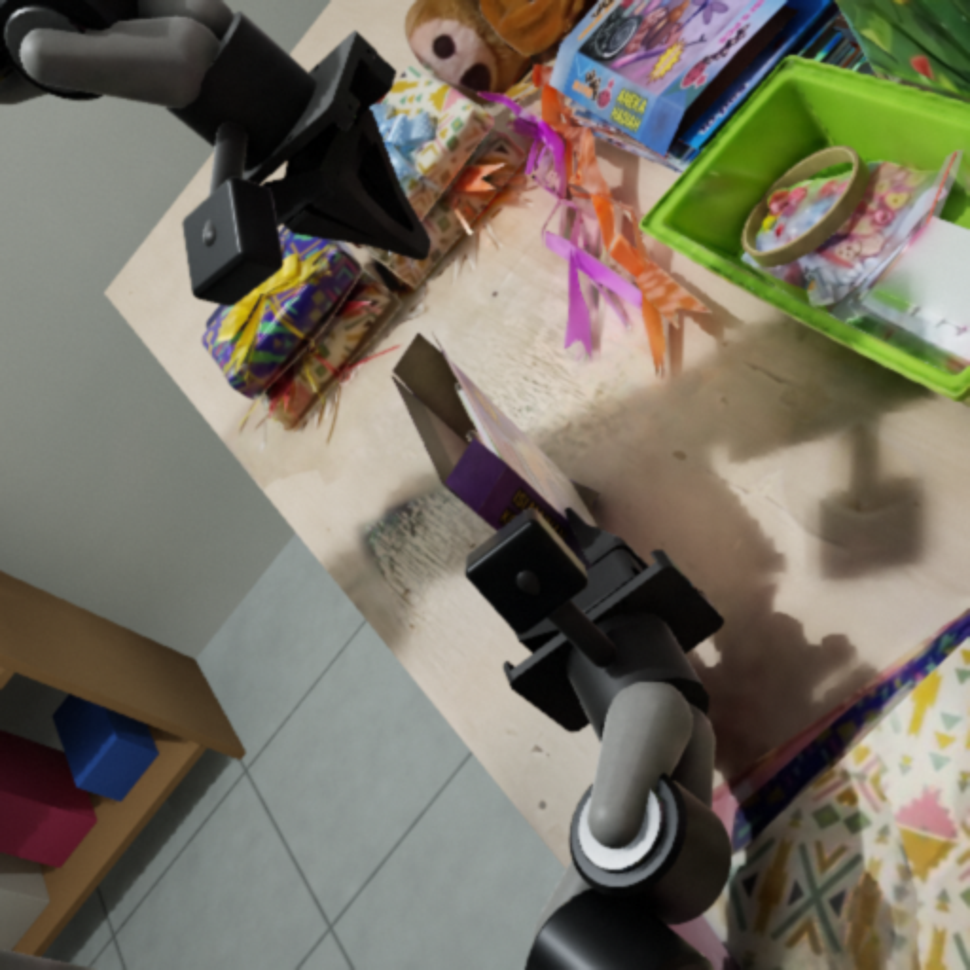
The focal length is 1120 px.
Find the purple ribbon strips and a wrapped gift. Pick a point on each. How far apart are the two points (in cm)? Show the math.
Purple ribbon strips: pixel (576, 323), depth ≈ 80.1 cm
Wrapped gift: pixel (347, 323), depth ≈ 96.4 cm
Offset in the image plane ≈ 18.6 cm
Depth offset = 96.4 − 80.1 = 16.3 cm
Straight-line distance = √(offset in the image plane² + depth offset²) = √(18.6² + 16.3²) = 24.7 cm
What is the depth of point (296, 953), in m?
1.785
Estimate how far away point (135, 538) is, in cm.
214.1
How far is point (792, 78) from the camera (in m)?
0.716
